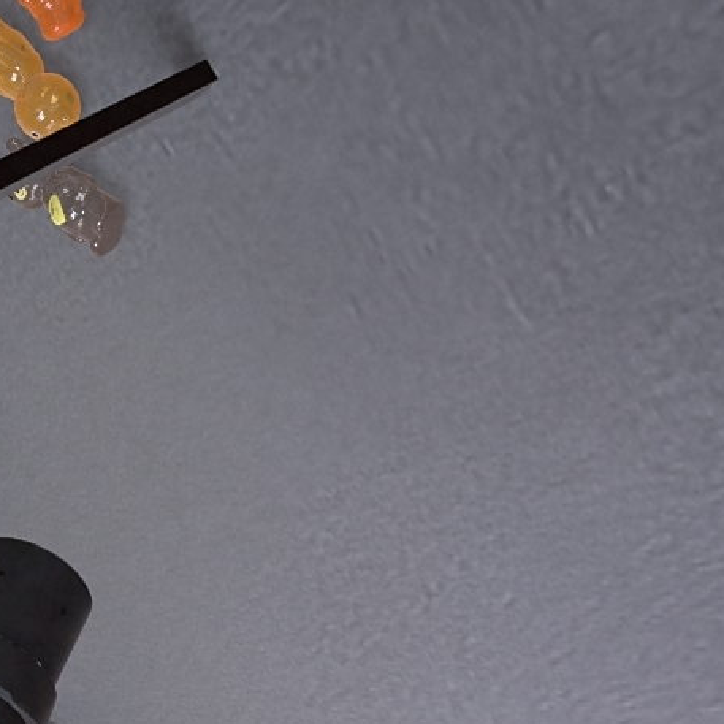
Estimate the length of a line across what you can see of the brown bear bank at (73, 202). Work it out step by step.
True span ≈ 7.9 cm
Endpoints: (58, 227), (91, 175)
Span in pixels = √((91 - 58)² + (227 - 175)²) = 62 px
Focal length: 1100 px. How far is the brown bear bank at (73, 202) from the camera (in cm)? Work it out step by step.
Depth = focal length × true span / span in pixels = 1100 × 7.9 / 62 = 140.2 cm
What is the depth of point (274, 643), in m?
1.718
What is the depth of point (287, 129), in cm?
116.7
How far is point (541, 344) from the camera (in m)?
1.122
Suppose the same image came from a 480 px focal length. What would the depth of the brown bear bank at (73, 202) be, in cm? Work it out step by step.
Depth = focal length × true span / span in pixels = 480 × 7.9 / 62 = 61.2 cm
